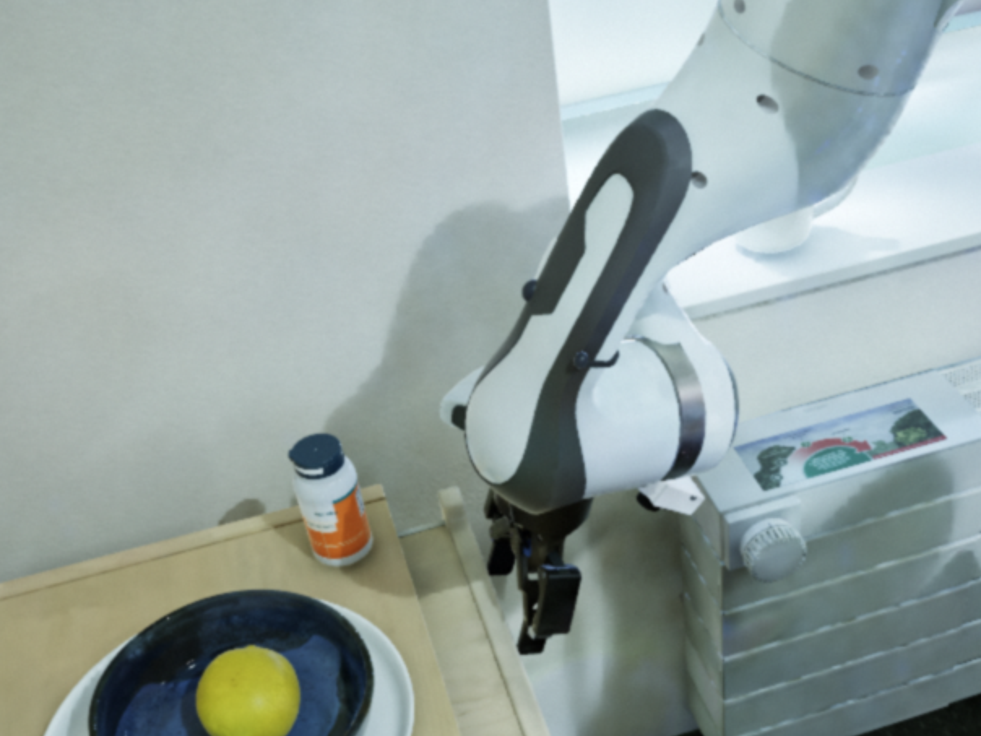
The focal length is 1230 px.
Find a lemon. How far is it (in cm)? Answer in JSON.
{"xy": [255, 681], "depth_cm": 81.5}
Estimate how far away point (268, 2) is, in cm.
88.9
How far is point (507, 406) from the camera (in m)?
0.72
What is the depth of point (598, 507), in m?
1.30
